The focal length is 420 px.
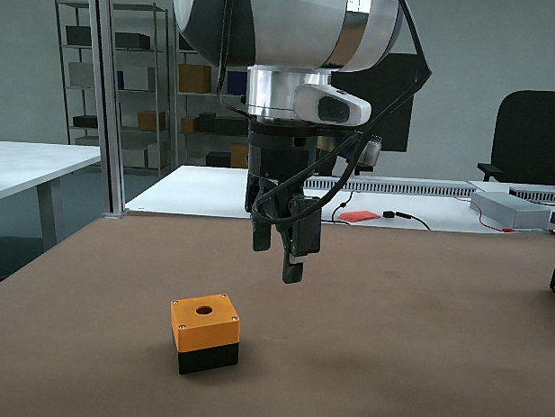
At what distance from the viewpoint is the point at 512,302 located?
0.732 meters

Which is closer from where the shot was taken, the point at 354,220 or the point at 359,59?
the point at 359,59

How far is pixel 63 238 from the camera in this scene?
1817mm

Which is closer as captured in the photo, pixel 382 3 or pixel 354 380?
pixel 382 3

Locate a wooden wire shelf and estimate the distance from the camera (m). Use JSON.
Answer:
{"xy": [554, 276], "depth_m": 0.773}

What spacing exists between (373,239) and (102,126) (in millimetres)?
715

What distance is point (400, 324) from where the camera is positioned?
2.119ft

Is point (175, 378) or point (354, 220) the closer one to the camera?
point (175, 378)

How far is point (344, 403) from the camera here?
0.480 m

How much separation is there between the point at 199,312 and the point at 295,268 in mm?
187

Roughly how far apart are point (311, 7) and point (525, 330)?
0.603m

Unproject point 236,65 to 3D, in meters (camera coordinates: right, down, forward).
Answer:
(-0.032, -0.110, 0.321)

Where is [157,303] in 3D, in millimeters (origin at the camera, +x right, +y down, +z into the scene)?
(-193, 152, 674)

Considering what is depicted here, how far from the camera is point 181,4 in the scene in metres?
0.290

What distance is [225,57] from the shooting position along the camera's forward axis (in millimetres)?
285

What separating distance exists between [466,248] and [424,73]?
0.793m

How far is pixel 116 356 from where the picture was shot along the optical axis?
542mm

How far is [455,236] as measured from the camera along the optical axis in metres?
1.047
